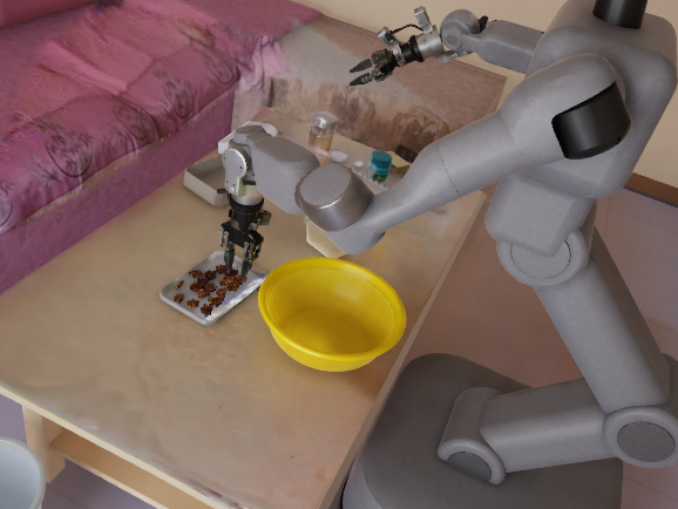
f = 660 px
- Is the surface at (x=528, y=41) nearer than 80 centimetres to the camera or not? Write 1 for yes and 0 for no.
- 0
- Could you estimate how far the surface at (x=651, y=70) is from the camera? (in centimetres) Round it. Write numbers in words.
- Eighty-nine centimetres.
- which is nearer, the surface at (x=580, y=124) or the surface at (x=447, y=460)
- The surface at (x=580, y=124).
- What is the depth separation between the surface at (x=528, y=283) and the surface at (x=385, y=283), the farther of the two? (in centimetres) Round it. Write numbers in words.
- Twenty-two centimetres.
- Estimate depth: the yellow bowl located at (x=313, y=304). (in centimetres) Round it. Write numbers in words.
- One hundred forty-three centimetres.
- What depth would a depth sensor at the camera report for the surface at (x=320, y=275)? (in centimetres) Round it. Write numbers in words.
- One hundred forty-three centimetres.
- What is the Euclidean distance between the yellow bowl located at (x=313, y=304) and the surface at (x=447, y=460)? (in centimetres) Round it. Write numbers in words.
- Forty-six centimetres.
